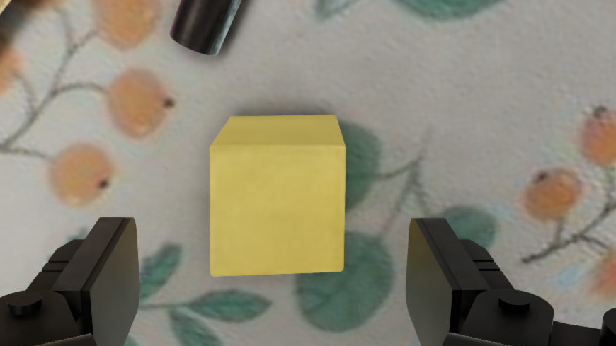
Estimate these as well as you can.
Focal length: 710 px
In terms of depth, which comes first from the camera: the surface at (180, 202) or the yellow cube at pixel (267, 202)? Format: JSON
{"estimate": "yellow cube at pixel (267, 202)"}

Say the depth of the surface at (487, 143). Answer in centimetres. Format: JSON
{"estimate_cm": 21.3}

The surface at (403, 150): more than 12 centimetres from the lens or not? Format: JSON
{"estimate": true}

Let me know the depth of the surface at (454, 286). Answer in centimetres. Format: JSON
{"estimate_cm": 12.1}

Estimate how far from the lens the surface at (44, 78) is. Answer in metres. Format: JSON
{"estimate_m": 0.203}

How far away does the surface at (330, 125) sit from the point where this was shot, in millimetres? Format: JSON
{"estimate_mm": 194}

